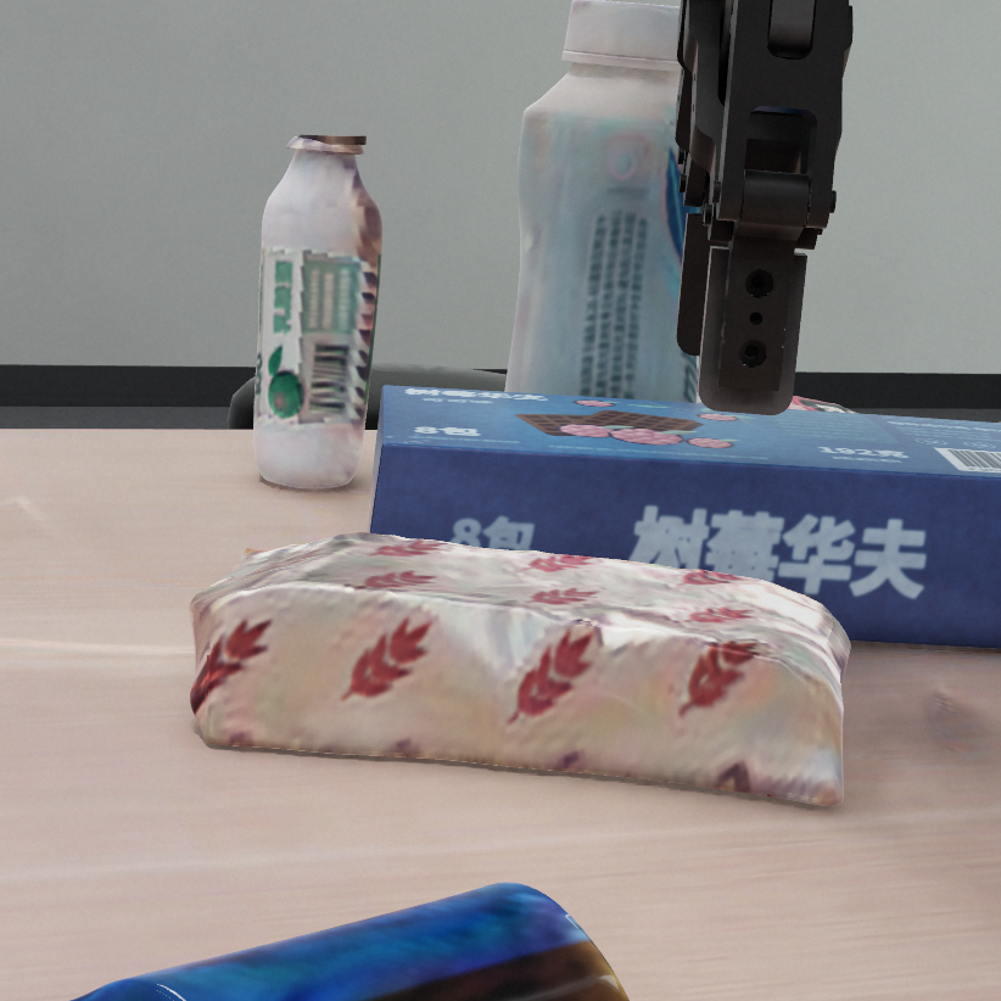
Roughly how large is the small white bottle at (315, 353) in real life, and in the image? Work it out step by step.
Physical size ~ 12.0 cm
Edge pixels: (308, 488), (327, 135)
Size in pixels = sqrt((327 - 308)**2 + (488 - 135)**2) = 354 px
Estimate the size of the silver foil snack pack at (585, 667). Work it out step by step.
Physical size ~ 15.1 cm
Edge pixels: (192, 628), (841, 694)
Size in pixels = sqrt((841 - 192)**2 + (694 - 628)**2) = 652 px
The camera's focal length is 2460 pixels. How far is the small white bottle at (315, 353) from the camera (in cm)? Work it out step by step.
Depth = focal length * physical size / size in pixels = 2460 * 12.0 / 354 = 83.4 cm
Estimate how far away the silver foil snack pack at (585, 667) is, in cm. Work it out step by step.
Depth = focal length * physical size / size in pixels = 2460 * 15.1 / 652 = 57.0 cm
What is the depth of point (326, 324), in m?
0.83
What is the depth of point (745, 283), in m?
0.56
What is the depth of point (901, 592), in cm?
69.7
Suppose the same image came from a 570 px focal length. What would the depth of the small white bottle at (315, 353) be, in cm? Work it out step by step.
Depth = focal length * physical size / size in pixels = 570 * 12.0 / 354 = 19.3 cm
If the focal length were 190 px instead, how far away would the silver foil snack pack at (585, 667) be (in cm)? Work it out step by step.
Depth = focal length * physical size / size in pixels = 190 * 15.1 / 652 = 4.4 cm
